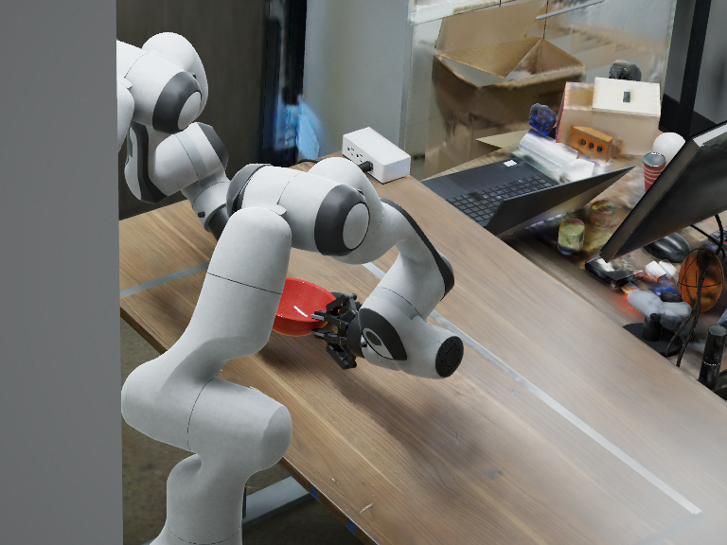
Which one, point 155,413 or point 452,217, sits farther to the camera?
point 452,217

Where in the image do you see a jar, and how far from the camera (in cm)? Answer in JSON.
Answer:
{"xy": [602, 218], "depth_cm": 430.4}

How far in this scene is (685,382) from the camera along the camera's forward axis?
365.2 cm

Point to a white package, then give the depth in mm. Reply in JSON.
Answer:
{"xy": [539, 144], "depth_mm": 4571}

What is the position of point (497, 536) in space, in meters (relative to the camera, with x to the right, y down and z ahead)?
(0.212, 0.418, 3.278)

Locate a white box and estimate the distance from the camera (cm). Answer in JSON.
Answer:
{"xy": [382, 153], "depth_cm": 417.0}

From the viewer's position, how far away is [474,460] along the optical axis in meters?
3.44

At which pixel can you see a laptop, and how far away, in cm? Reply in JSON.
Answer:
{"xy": [501, 195], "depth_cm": 437.6}

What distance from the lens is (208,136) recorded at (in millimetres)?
3676

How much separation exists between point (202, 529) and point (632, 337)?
1096 mm

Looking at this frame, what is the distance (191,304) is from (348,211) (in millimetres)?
911

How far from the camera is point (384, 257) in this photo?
393.5 centimetres

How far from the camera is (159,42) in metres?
3.38

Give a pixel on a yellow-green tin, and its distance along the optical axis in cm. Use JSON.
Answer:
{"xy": [571, 228], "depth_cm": 421.3}

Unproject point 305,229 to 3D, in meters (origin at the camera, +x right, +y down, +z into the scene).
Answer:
(-0.082, -0.061, 2.934)

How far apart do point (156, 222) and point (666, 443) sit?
3.624 ft

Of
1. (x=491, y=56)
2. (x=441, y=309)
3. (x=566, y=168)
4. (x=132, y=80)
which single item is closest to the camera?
(x=132, y=80)

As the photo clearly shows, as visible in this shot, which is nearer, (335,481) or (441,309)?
(335,481)

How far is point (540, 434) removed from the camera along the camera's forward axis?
350.4 centimetres

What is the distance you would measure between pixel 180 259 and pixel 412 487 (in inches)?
30.31

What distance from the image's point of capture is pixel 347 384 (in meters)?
3.59

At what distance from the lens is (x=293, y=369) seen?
3621 mm
